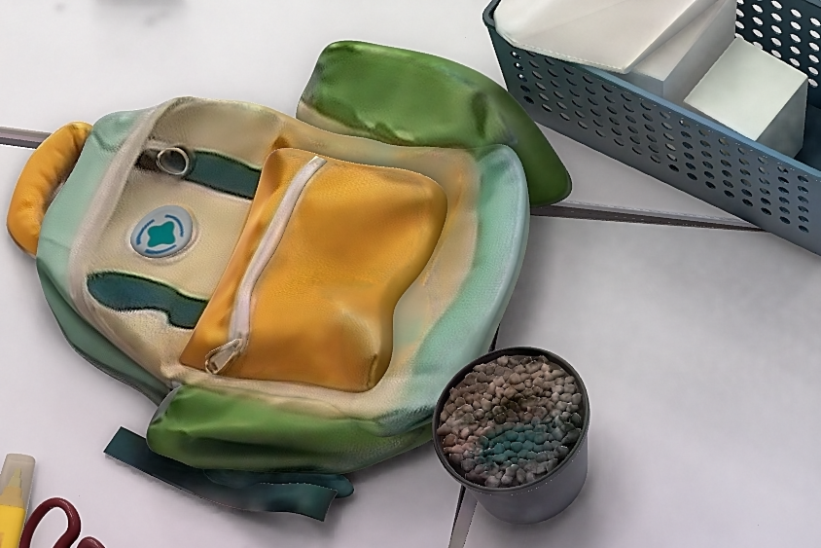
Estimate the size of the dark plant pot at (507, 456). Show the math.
Physical size ≈ 12.4 cm
Edges: (511, 347), (511, 523)
Size in the image = 523 - 347 = 176 px
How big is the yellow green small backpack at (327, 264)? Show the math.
Physical size ≈ 36.3 cm
Edges: (94, 366), (562, 163)
Size in the image = √((562 - 94)² + (366 - 163)²) = 510 px
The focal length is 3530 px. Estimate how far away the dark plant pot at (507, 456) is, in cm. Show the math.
Distance from the camera = focal length × physical size / size in the image = 3530 × 12.4 / 176 = 248.7 cm
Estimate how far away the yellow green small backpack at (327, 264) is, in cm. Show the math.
Distance from the camera = focal length × physical size / size in the image = 3530 × 36.3 / 510 = 251.3 cm
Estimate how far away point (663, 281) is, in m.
2.52
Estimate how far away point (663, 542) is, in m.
2.42
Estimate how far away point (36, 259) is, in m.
2.50
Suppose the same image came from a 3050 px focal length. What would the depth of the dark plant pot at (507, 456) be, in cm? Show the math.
Distance from the camera = focal length × physical size / size in the image = 3050 × 12.4 / 176 = 214.9 cm
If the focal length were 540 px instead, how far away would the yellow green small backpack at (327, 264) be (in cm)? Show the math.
Distance from the camera = focal length × physical size / size in the image = 540 × 36.3 / 510 = 38.4 cm
